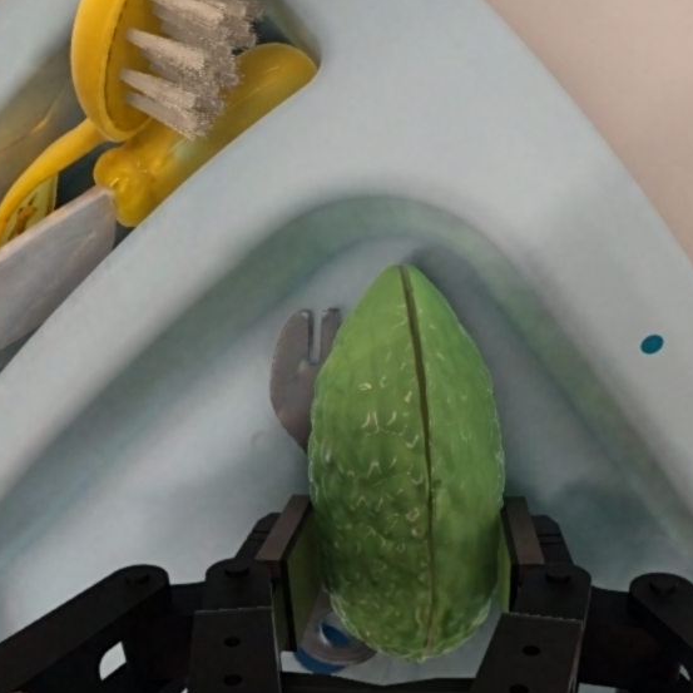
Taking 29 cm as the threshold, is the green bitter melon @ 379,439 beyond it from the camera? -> no
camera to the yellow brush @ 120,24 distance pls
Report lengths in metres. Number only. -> 0.088
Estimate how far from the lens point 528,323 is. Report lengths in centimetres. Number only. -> 13.3
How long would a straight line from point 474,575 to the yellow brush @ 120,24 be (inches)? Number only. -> 4.9
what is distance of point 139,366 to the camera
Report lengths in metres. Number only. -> 0.125
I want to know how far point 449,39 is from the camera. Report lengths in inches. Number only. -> 3.9
